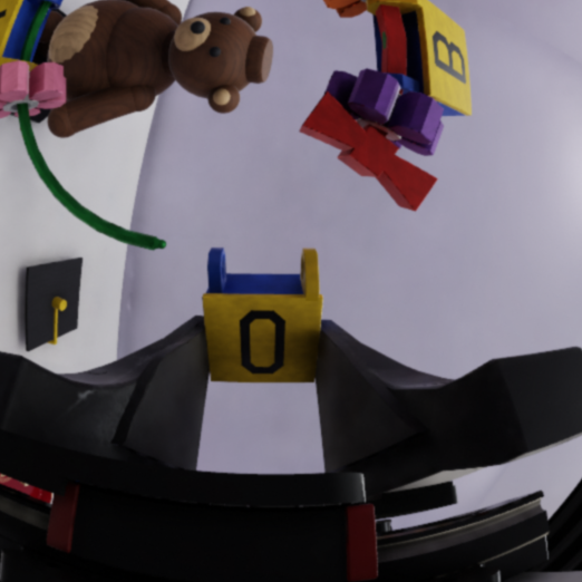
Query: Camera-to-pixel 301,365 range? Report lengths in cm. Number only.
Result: 13.1
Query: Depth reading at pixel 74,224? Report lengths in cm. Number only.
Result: 37.1
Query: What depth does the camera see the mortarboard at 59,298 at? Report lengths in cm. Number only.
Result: 34.1
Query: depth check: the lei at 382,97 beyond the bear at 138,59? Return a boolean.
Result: False
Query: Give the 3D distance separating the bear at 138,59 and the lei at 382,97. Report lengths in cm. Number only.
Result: 19.9
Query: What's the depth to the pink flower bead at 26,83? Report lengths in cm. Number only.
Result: 8.0
